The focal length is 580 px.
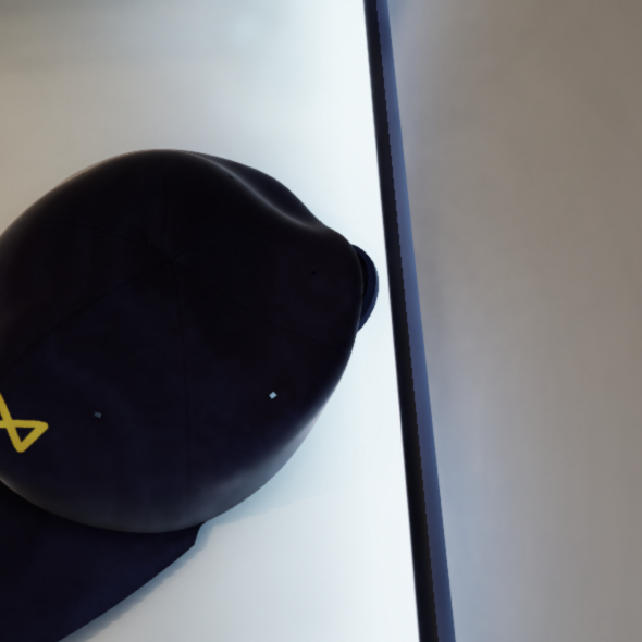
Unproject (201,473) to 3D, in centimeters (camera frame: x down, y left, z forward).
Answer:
(5.8, 4.6, 21.8)

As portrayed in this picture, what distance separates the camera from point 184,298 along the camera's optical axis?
0.21 m

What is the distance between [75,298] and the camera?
192 mm

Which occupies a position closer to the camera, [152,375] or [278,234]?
[152,375]

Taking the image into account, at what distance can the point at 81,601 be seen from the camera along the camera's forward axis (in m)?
0.23

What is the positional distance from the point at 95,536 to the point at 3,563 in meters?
0.03

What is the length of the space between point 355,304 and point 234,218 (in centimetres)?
6.4

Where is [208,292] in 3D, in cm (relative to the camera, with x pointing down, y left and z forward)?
(-1.1, 4.3, 21.8)

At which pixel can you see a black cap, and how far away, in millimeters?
[239, 283], 229 millimeters

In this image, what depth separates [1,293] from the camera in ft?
0.66

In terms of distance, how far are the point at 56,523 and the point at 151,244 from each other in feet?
0.41

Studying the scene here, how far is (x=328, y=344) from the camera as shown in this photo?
238 mm

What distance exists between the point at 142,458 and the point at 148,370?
35mm

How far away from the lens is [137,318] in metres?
0.20

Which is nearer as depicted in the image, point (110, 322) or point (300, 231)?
point (110, 322)

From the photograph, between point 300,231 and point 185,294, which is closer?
point 185,294

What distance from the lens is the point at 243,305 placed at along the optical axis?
226mm

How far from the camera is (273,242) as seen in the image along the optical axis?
0.805 feet
